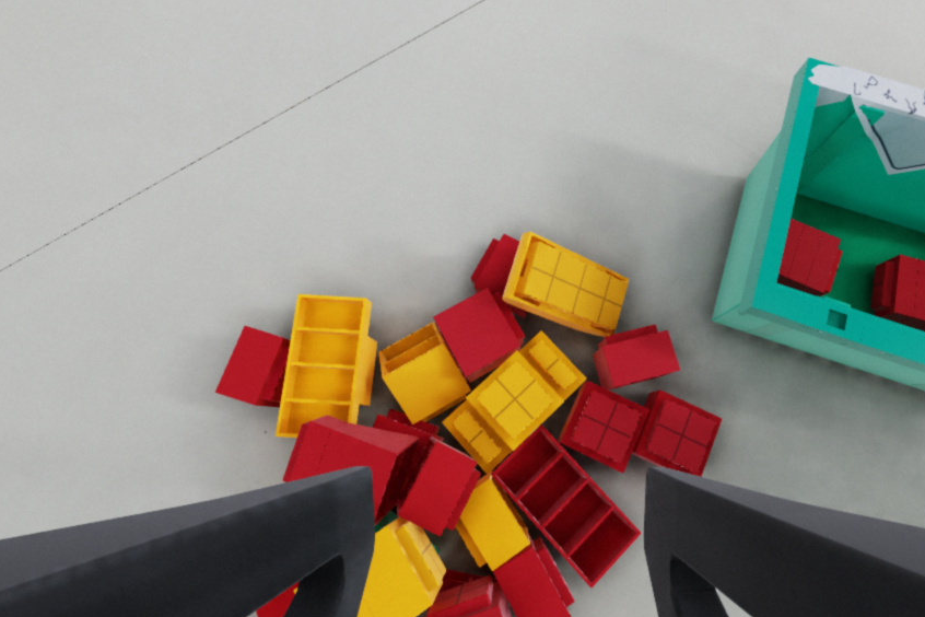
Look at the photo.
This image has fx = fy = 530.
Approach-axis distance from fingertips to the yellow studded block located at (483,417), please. 0.148 m
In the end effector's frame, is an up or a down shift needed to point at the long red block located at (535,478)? down
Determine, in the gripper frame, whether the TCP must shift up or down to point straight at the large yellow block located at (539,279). up
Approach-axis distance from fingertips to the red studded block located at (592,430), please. 0.151 m
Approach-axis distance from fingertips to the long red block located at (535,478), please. 0.144 m
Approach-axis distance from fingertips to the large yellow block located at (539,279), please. 0.157 m
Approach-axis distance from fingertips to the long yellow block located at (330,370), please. 0.158 m
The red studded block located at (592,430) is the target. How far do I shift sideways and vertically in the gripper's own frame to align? 0.034 m right / 0.054 m down
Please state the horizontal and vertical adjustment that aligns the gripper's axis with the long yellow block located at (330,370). 0.086 m left / 0.027 m down
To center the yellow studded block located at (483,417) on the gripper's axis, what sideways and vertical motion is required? 0.015 m left / 0.046 m down
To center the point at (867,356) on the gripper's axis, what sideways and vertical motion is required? 0.163 m right / 0.021 m down
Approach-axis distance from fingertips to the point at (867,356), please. 0.160 m
